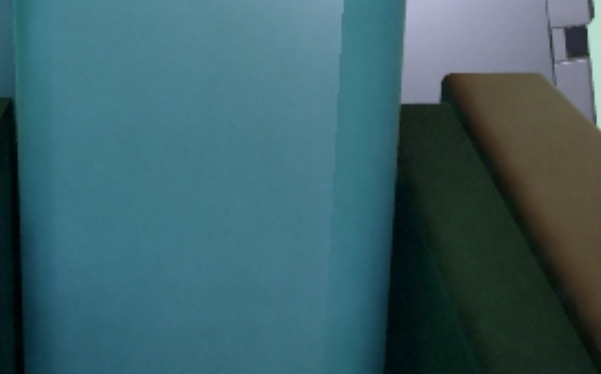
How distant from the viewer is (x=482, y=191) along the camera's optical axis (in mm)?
52

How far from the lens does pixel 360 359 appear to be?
5.1 centimetres

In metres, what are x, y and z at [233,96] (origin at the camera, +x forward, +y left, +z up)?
(0.047, 0.002, 0.003)

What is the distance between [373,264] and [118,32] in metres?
0.01

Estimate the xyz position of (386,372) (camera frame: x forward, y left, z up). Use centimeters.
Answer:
(5.8, -0.3, -0.7)

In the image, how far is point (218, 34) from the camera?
0.152ft

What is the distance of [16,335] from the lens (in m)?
0.06

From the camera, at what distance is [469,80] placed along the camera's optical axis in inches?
2.41

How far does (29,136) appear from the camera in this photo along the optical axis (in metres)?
0.05

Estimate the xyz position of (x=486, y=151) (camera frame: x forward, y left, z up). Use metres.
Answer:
(0.055, -0.007, 0.001)

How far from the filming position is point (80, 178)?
48mm

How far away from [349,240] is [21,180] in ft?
0.04

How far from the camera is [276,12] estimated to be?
0.05m

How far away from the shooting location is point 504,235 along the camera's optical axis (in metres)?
0.05
